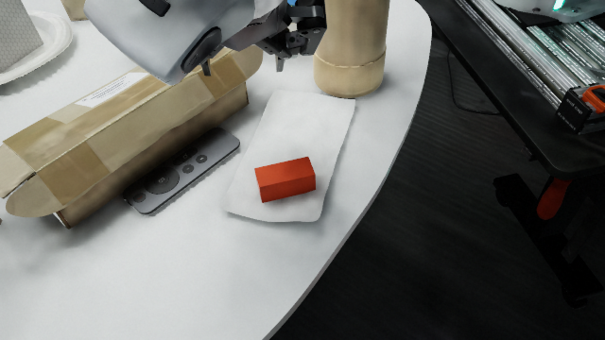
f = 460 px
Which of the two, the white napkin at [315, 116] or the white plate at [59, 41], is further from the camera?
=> the white plate
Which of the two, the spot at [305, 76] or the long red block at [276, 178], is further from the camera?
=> the spot at [305, 76]
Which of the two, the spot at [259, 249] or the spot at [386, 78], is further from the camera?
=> the spot at [386, 78]
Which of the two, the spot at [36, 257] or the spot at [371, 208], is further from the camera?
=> the spot at [371, 208]
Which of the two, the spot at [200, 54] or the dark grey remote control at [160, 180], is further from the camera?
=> the dark grey remote control at [160, 180]
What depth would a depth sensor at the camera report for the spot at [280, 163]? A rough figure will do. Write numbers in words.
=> forty-nine centimetres
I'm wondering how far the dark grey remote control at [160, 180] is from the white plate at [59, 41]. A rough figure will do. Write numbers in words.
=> thirty-four centimetres
